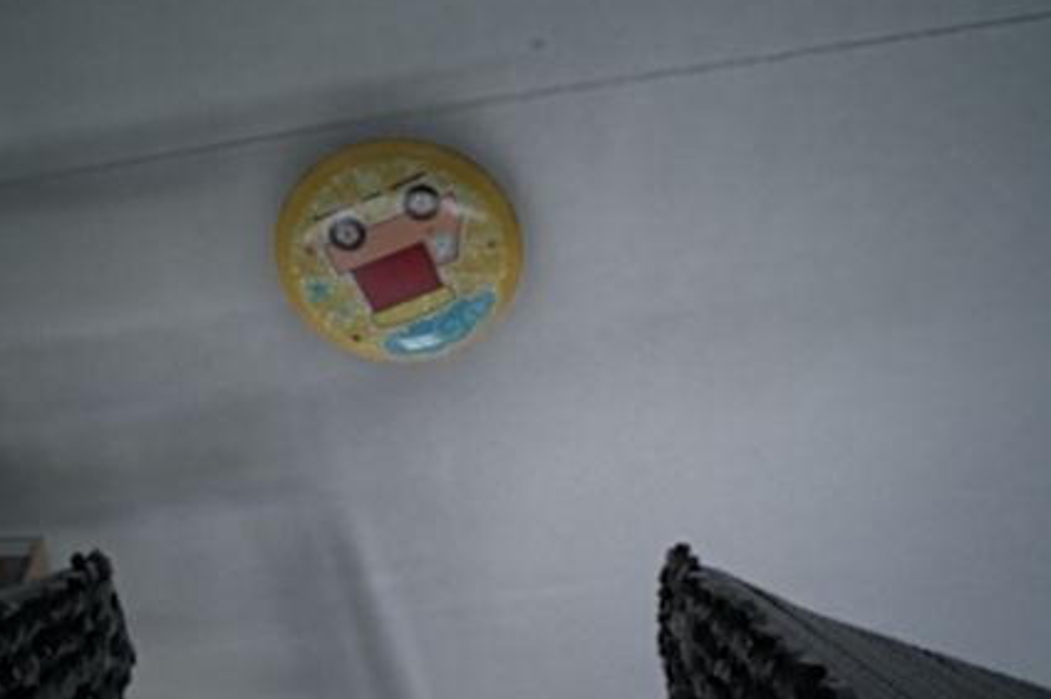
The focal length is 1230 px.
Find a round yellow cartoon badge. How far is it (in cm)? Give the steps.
Pixel: (375, 236)
Endpoints: (275, 249), (523, 249)
Span in the image = 523 − 275 = 248 px
Actual span ≈ 4.2 cm
Depth = focal length × actual span / span in the image = 1230 × 4.2 / 248 = 20.8 cm
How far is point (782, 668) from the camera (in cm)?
10.3
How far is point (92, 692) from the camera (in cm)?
14.4
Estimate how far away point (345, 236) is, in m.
0.21
